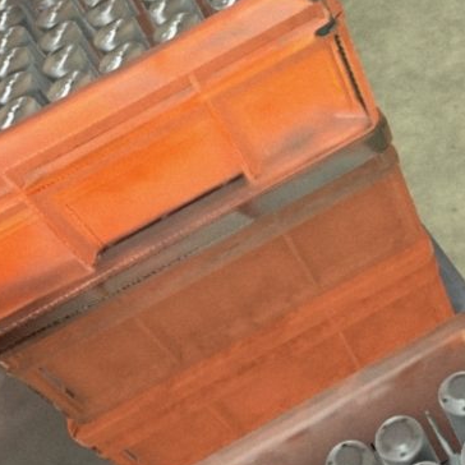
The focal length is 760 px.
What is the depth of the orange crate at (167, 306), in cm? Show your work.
True size: about 29.9 cm
Edge pixels: (29, 387), (402, 171)
Size in the image = sqrt((402 - 29)^2 + (387 - 171)^2) = 431 px
Distance from the camera = focal length * true size / size in the image = 760 * 29.9 / 431 = 52.7 cm
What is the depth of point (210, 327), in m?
0.56
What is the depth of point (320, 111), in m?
0.48
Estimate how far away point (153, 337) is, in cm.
53.3
